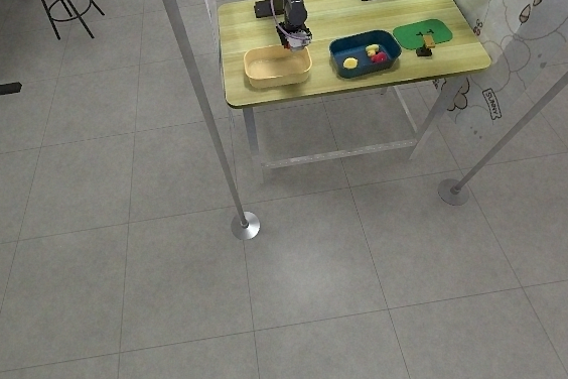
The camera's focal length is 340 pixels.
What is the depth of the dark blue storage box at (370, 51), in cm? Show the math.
Actual size ≈ 24.8 cm
Opposite edges: (331, 61), (398, 45)
Size in the image = √((398 - 331)² + (61 - 45)²) = 69 px
Depth = focal length · actual size / size in the image = 340 · 24.8 / 69 = 122.2 cm
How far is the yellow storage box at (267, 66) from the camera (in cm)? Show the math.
Actual size ≈ 24.4 cm
Opposite edges: (244, 70), (310, 60)
Size in the image = √((310 - 244)² + (70 - 60)²) = 67 px
Depth = focal length · actual size / size in the image = 340 · 24.4 / 67 = 123.8 cm
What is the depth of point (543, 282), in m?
1.486
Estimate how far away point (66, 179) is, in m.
1.970
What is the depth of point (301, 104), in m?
2.121
